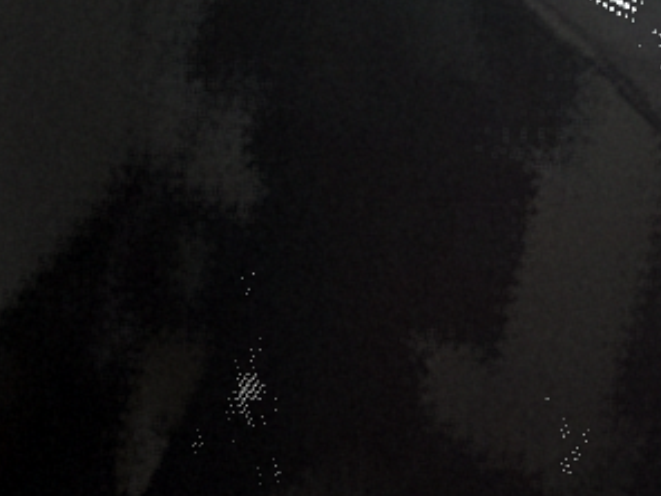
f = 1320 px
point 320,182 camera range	165 mm
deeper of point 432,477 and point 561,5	point 432,477
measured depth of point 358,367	178 mm
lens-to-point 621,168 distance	160 mm
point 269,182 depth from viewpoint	167 mm
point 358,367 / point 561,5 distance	55 mm
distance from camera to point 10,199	188 mm
